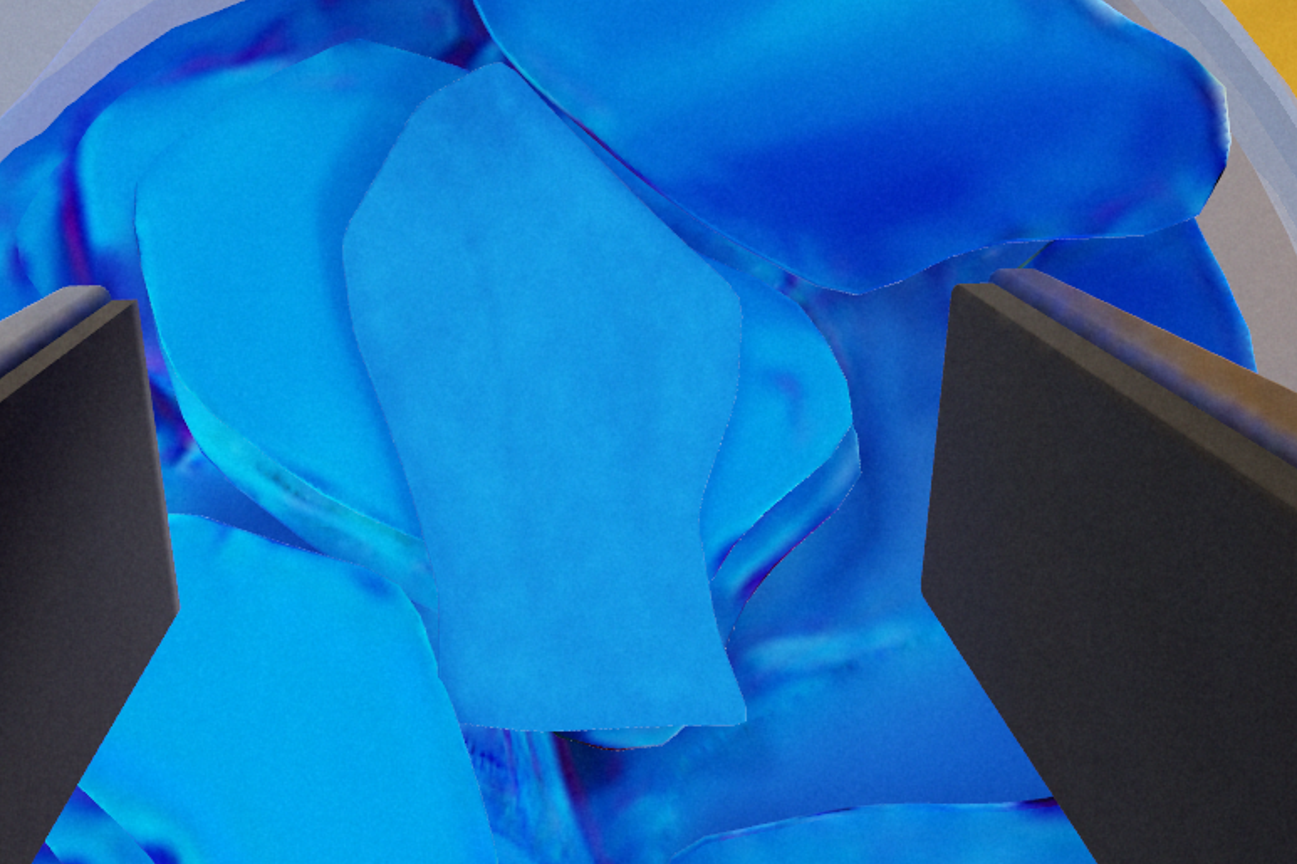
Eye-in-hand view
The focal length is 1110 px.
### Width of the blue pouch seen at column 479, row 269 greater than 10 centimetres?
no

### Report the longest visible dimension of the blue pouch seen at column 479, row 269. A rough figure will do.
10 centimetres

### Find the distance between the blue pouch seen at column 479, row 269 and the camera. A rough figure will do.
17 centimetres

